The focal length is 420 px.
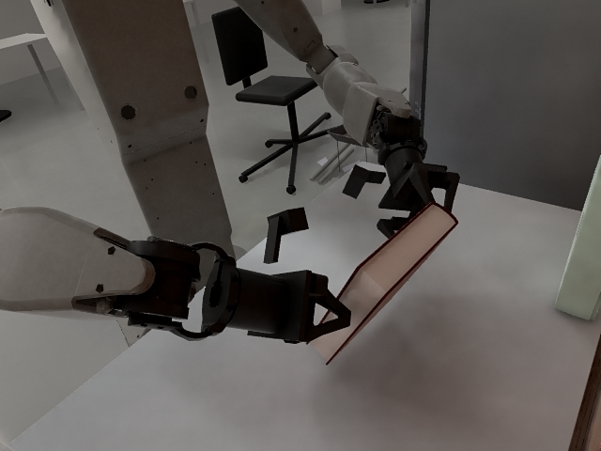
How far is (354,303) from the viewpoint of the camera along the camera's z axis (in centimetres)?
47.3

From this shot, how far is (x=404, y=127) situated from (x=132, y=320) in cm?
51.2

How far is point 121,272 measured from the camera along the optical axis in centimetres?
32.2

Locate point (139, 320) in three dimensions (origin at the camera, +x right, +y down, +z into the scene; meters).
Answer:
(-0.131, 0.078, 0.339)

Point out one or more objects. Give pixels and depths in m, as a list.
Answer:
- dark red book [389, 277]: 0.438 m

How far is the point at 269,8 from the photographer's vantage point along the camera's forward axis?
89.3 centimetres

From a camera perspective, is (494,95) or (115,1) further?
(494,95)

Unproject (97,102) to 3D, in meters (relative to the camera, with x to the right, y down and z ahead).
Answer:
(-0.366, -0.221, 0.750)

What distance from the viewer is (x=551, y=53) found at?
100.9 centimetres

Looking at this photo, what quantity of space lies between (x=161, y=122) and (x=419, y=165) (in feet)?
1.568

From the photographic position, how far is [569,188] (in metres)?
1.153

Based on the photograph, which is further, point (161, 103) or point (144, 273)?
point (161, 103)

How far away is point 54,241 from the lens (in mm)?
343

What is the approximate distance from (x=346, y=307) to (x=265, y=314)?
0.121 meters

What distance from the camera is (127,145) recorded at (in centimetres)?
76.7

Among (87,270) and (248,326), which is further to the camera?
(248,326)

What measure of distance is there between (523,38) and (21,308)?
1.165m

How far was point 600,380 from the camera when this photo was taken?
0.597m
